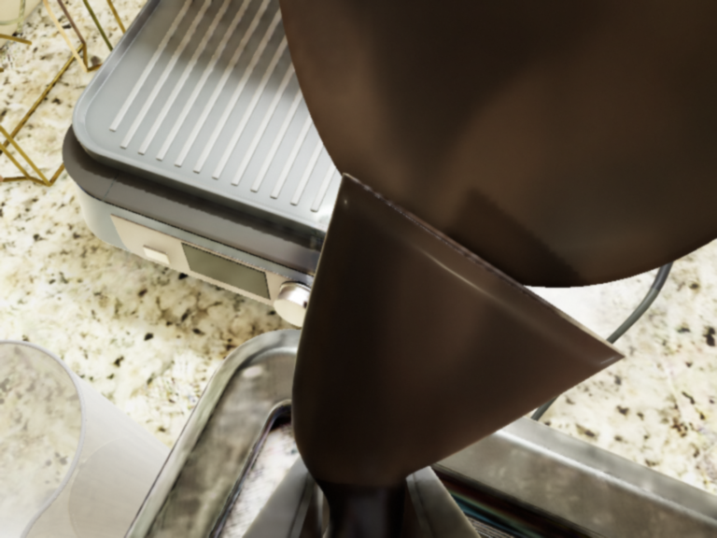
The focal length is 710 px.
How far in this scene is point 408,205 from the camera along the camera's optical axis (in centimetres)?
10.4

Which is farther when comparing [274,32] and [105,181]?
[274,32]

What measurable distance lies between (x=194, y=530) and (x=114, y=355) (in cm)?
27.3

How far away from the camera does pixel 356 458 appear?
0.094 m

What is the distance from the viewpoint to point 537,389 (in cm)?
8.8

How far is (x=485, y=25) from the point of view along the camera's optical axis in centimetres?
9.3

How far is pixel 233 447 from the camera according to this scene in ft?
0.908

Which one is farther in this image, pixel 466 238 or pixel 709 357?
pixel 709 357

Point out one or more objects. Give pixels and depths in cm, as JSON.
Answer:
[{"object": "wire rack", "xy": [65, 67], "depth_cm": 62.9}]

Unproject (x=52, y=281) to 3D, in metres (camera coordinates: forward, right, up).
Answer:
(0.540, -0.234, -0.010)

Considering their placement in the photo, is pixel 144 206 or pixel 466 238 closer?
pixel 466 238

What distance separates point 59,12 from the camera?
0.663m

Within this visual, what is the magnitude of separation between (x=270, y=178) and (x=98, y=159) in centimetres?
12.3

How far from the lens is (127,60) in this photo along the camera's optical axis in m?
0.516

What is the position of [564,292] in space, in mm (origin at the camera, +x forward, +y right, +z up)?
(506, 148, -17)

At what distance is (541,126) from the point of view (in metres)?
0.097

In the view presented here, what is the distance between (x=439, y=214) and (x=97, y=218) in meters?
0.443
